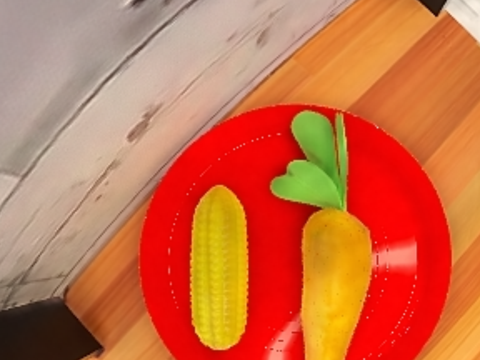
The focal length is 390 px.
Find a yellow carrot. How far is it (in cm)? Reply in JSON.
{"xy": [347, 255], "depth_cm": 19.5}
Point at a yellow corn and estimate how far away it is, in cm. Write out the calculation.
Location: (209, 275)
Edges: (219, 185), (219, 349)
Apparent size = 349 - 185 = 164 px
True size ~ 9.0 cm
Distance from the camera = focal length * true size / apparent size = 390 * 9.0 / 164 = 21.4 cm
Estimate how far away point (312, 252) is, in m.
0.20
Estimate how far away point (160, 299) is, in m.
0.22
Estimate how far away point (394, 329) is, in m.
0.23
